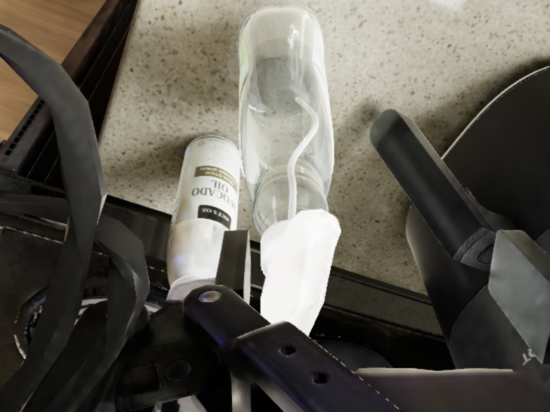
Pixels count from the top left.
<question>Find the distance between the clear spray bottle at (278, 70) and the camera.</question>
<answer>approx. 317 millimetres</answer>
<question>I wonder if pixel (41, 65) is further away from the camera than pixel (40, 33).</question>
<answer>no</answer>
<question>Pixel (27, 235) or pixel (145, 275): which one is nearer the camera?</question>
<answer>pixel (145, 275)</answer>
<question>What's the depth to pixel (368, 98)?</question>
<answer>approx. 468 millimetres</answer>
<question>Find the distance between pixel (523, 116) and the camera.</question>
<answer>approx. 417 millimetres</answer>
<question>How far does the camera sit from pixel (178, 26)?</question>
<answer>approx. 424 millimetres</answer>
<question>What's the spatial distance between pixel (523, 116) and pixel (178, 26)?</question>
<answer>approx. 285 millimetres</answer>
